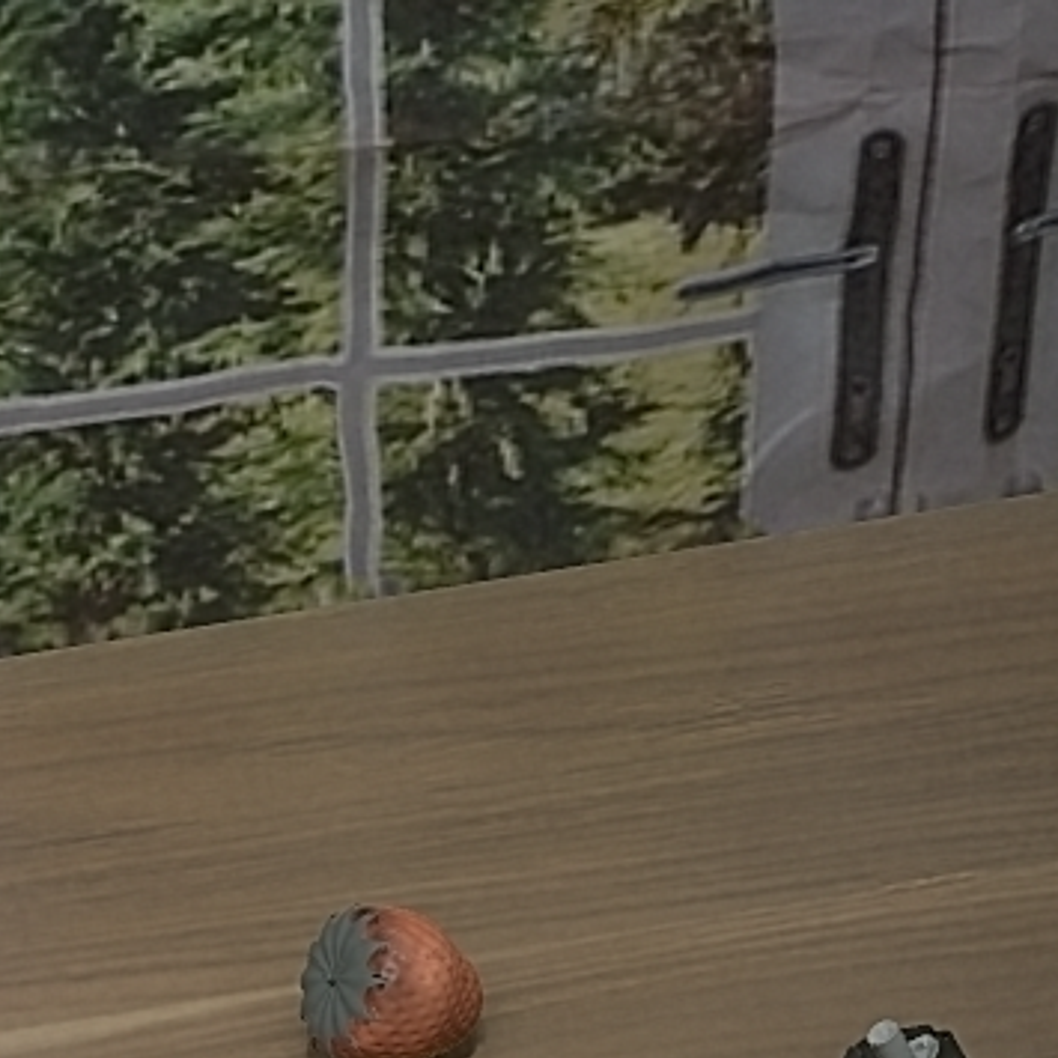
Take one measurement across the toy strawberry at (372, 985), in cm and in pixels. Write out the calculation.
Physical span ≈ 4.9 cm
Opposite edges: (307, 966), (479, 1017)
Apparent span = sqrt((479 - 307)^2 + (1017 - 966)^2) = 179 px
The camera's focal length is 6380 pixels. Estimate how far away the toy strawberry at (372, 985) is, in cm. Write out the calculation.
Depth = focal length * physical span / apparent span = 6380 * 4.9 / 179 = 174.6 cm
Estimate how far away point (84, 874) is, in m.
1.826
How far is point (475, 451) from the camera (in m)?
1.884
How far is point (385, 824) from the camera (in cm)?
183.3
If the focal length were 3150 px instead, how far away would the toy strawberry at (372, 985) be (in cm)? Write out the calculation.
Depth = focal length * physical span / apparent span = 3150 * 4.9 / 179 = 86.2 cm
